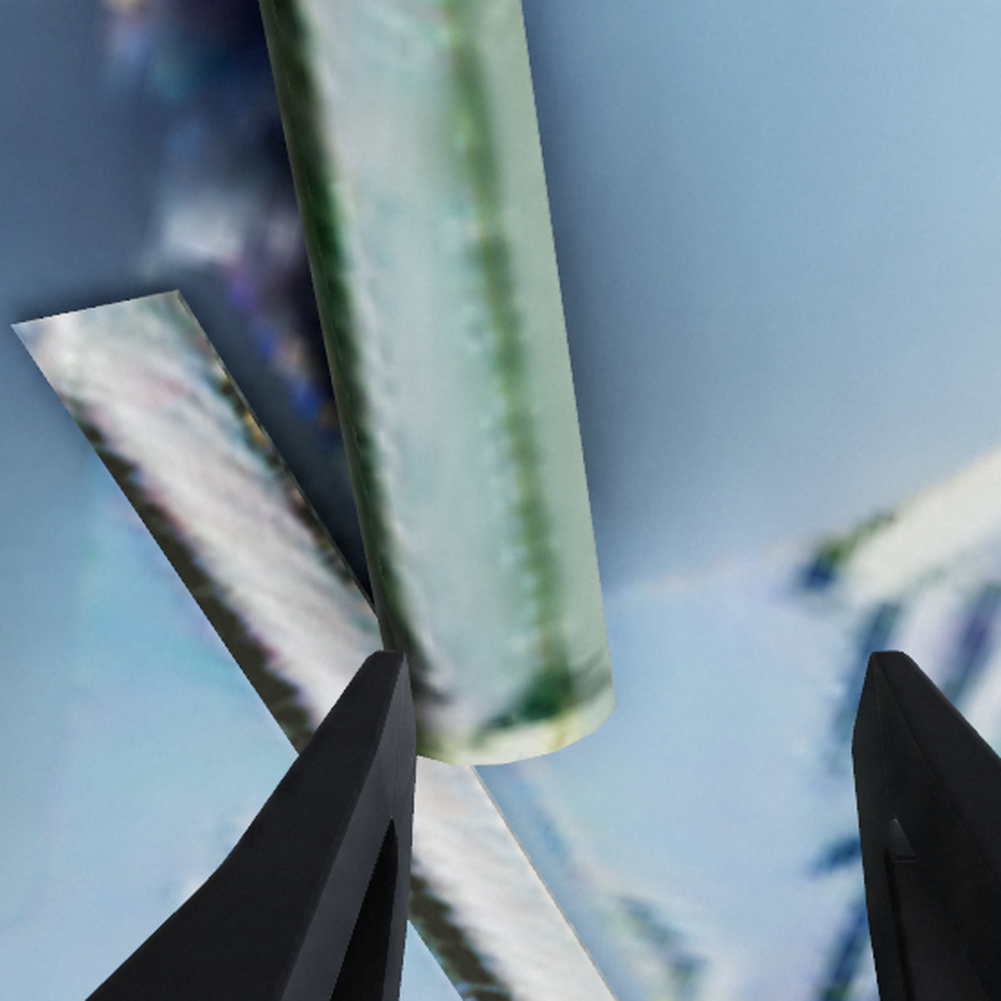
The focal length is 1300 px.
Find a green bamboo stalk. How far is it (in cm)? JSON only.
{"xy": [447, 243], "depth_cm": 14.8}
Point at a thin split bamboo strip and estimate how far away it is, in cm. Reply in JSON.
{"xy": [144, 438], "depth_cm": 18.2}
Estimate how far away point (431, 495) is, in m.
0.157
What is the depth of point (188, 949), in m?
0.079
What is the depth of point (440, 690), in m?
0.165
